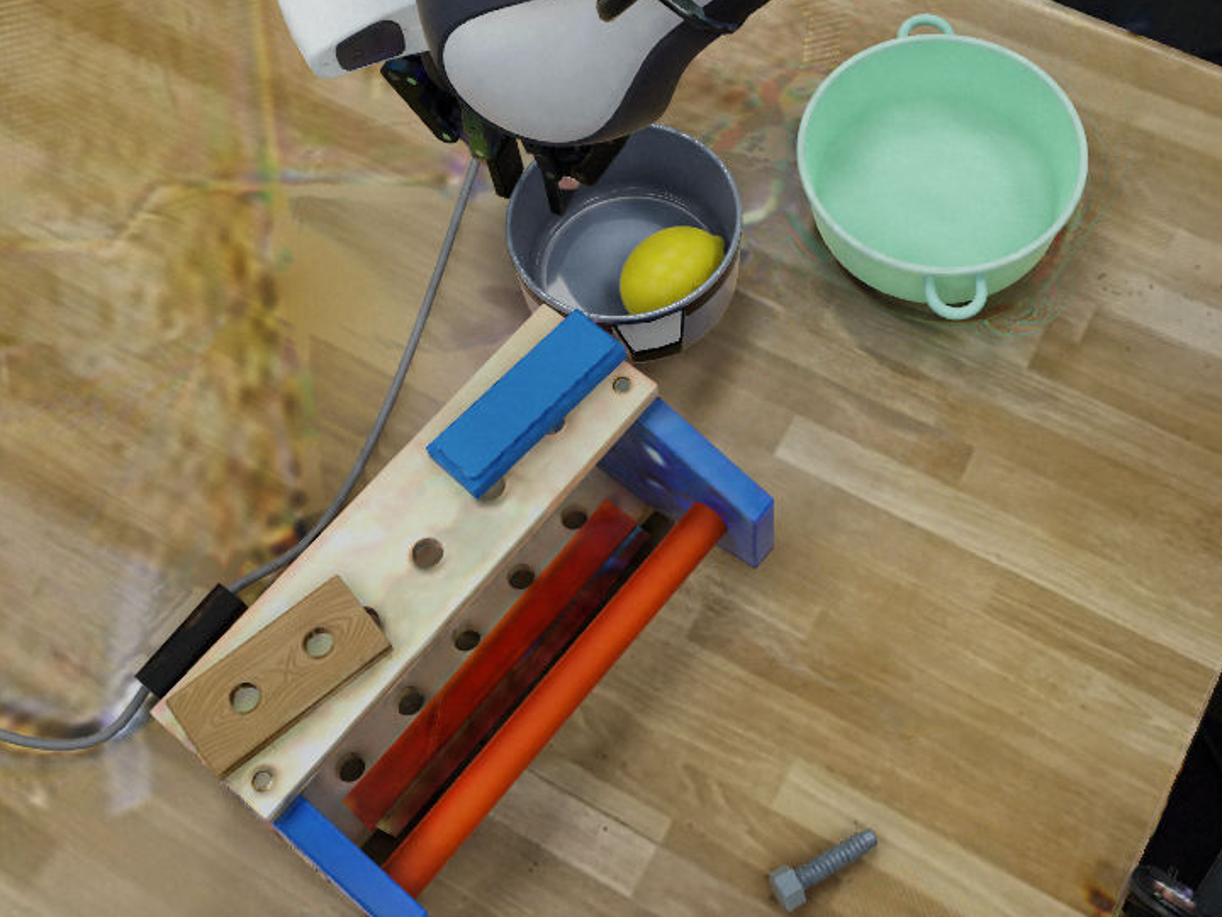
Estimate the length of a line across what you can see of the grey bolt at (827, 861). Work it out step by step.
Physical span ≈ 5.3 cm
Edge pixels: (775, 894), (873, 833)
Span in pixels = sqrt((873 - 775)^2 + (894 - 833)^2) = 115 px
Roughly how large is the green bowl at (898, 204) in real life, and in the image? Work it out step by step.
Physical span ≈ 15.6 cm
Edge pixels: (823, 81), (1048, 245)
Span in pixels = sqrt((1048 - 823)^2 + (245 - 81)^2) = 278 px
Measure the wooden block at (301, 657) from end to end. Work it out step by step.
Physical span ≈ 8.7 cm
Edge pixels: (191, 742), (365, 609)
Span in pixels = sqrt((365 - 191)^2 + (742 - 609)^2) = 219 px
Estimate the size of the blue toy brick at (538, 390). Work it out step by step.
Physical span ≈ 9.5 cm
Edge pixels: (450, 475), (603, 329)
Span in pixels = sqrt((603 - 450)^2 + (475 - 329)^2) = 211 px
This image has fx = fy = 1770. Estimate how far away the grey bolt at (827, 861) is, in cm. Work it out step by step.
Depth = focal length * physical span / span in pixels = 1770 * 5.3 / 115 = 81.6 cm
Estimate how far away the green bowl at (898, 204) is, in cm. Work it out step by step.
Depth = focal length * physical span / span in pixels = 1770 * 15.6 / 278 = 99.3 cm
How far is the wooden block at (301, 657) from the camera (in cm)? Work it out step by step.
Depth = focal length * physical span / span in pixels = 1770 * 8.7 / 219 = 70.3 cm
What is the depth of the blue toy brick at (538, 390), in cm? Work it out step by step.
Depth = focal length * physical span / span in pixels = 1770 * 9.5 / 211 = 79.7 cm
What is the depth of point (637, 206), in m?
0.999
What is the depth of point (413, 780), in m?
0.830
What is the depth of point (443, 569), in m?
0.767
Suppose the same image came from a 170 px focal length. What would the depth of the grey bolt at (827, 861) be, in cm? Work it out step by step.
Depth = focal length * physical span / span in pixels = 170 * 5.3 / 115 = 7.8 cm
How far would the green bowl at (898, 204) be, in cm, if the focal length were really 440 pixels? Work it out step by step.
Depth = focal length * physical span / span in pixels = 440 * 15.6 / 278 = 24.7 cm
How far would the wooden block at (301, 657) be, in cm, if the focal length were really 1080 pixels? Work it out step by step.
Depth = focal length * physical span / span in pixels = 1080 * 8.7 / 219 = 42.9 cm
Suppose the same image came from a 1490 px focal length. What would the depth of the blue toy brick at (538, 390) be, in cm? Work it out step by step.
Depth = focal length * physical span / span in pixels = 1490 * 9.5 / 211 = 67.1 cm
